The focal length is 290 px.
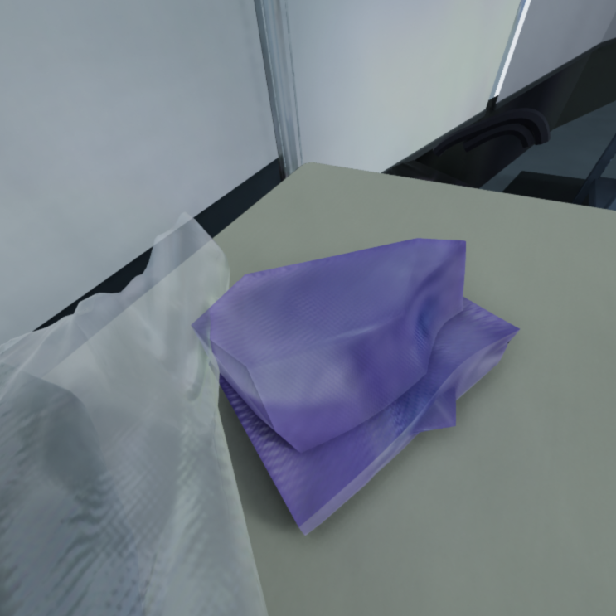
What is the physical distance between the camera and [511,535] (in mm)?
113

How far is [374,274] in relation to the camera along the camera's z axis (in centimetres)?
12.3

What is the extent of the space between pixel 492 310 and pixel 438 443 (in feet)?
0.324

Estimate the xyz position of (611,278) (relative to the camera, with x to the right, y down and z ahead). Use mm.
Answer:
(207, -21, 195)

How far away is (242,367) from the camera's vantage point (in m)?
0.104

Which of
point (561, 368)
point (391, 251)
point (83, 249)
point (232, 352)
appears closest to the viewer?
point (232, 352)

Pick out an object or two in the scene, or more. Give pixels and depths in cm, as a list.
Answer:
- purple package (365, 380): 11.2 cm

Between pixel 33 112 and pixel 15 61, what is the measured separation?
0.041 metres

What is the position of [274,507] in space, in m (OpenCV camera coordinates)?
(-0.015, 0.088, 0.126)

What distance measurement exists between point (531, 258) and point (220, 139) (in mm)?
517

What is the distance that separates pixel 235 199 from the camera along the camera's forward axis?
60.2 centimetres

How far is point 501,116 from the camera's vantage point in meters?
0.717

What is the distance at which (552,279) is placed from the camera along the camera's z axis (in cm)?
19.9

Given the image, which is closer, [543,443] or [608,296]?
[543,443]

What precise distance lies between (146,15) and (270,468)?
532 millimetres

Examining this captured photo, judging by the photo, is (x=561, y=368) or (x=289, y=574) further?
(x=561, y=368)

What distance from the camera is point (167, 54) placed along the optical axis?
1.304 feet

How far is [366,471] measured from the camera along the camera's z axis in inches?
4.15
